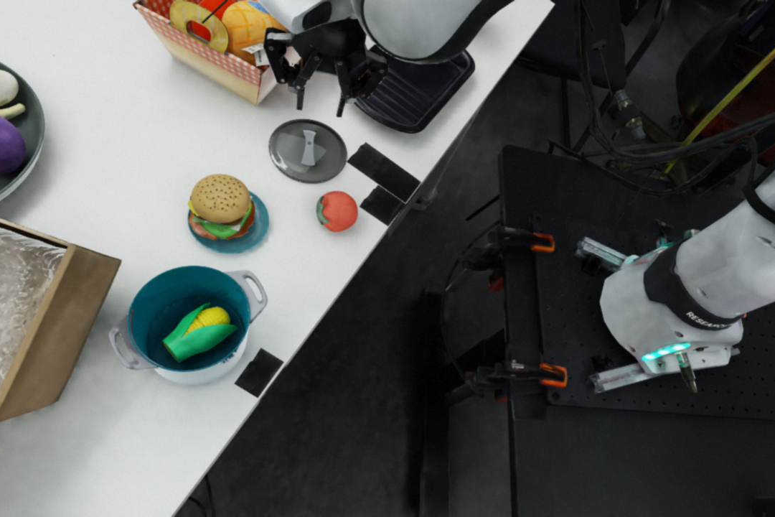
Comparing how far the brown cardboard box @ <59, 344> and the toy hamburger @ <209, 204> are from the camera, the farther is the toy hamburger.
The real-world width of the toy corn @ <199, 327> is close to 0.044m.
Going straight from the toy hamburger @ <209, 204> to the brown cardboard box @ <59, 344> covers 0.203m.
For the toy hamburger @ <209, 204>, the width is 0.078m.
